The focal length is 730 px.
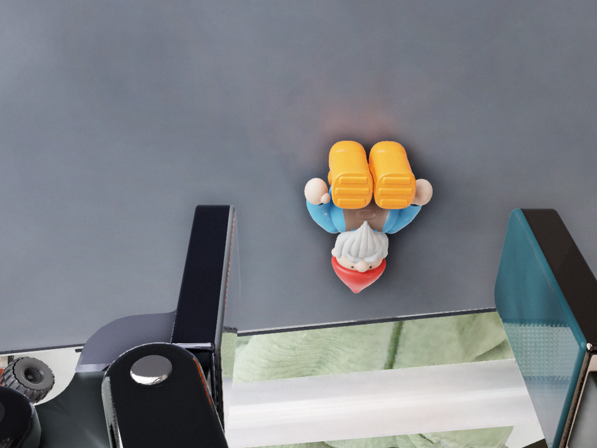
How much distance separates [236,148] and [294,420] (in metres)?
0.079

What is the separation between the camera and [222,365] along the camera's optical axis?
3.80 inches

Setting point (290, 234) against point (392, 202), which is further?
point (290, 234)

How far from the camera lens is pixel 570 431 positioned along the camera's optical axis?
10.3 cm

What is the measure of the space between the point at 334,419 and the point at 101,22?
4.46 inches

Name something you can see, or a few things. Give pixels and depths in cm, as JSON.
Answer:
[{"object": "small toy", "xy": [394, 192], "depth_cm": 13.6}]

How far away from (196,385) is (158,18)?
0.247 ft

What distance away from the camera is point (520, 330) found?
12.1cm

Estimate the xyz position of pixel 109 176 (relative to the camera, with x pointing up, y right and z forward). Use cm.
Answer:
(1.0, -3.9, 15.0)

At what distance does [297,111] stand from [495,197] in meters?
0.047

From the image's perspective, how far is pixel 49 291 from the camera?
16.7 cm

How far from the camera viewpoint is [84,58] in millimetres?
136

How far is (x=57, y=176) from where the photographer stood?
0.492ft

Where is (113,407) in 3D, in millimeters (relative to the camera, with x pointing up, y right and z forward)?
(-21, -21, 81)

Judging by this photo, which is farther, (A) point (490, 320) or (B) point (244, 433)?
(A) point (490, 320)

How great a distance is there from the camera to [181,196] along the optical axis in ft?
0.504

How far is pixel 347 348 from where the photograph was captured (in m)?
0.363

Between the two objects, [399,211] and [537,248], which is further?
[399,211]
